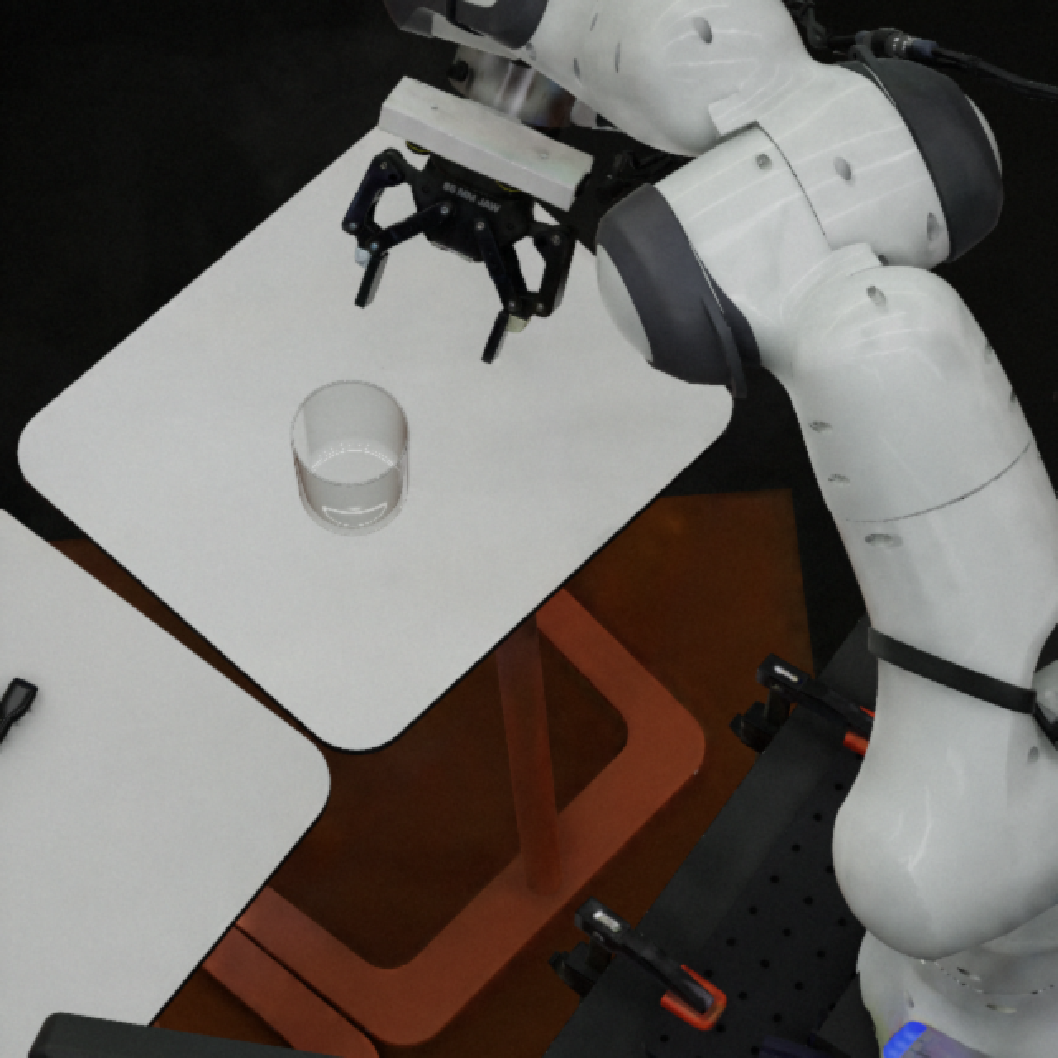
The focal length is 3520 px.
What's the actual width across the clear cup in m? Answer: 0.08 m.
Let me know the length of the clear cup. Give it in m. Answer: 0.11 m.
